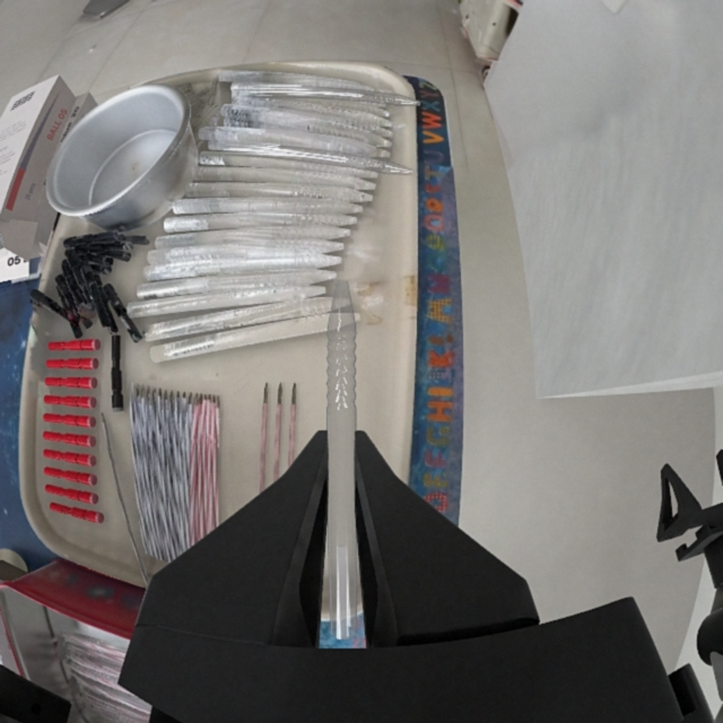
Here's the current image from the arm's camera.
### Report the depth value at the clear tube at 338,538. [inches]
Its depth is about 4.3 inches.

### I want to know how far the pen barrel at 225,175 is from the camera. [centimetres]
Depth: 21.6 centimetres.

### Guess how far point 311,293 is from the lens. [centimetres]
It's about 20.6 centimetres away.

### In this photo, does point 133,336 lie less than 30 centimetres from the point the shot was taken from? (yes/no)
Yes.

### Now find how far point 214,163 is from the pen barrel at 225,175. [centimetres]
roughly 1.9 centimetres

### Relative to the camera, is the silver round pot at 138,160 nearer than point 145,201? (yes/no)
No.

